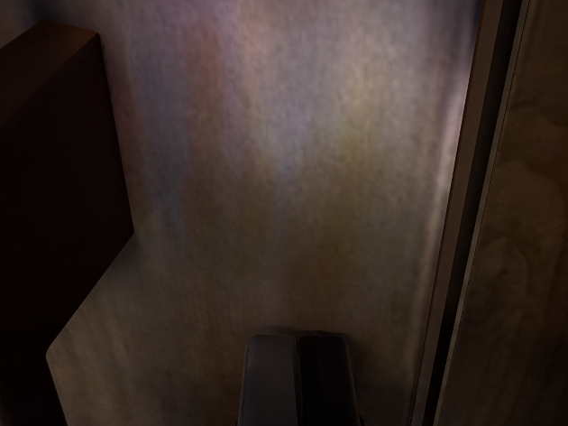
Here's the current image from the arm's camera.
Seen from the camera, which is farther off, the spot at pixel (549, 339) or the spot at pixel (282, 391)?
the spot at pixel (549, 339)
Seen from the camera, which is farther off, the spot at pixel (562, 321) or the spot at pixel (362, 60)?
the spot at pixel (562, 321)
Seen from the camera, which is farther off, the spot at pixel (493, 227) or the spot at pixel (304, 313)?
the spot at pixel (493, 227)
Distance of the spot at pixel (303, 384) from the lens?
9.5 cm
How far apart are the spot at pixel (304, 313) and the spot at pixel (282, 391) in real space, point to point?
2.2 cm
